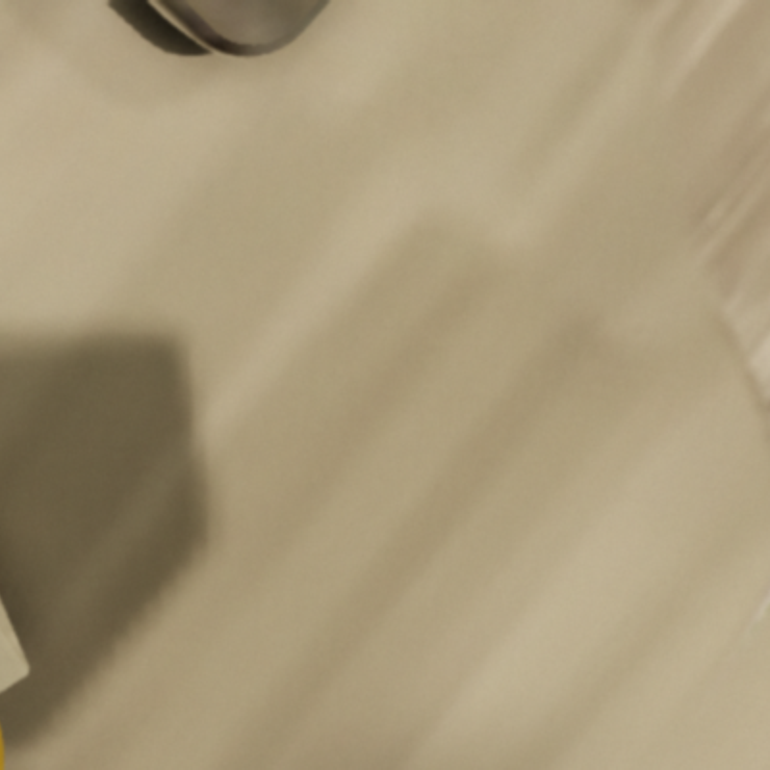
The fingertips would draw even with the spot at [316, 518] after a forward move of 9 cm.
The fingertips would draw even with the spot at [287, 272] after a forward move of 9 cm.
Measured against the claw, the spot at [287, 272] lies left.
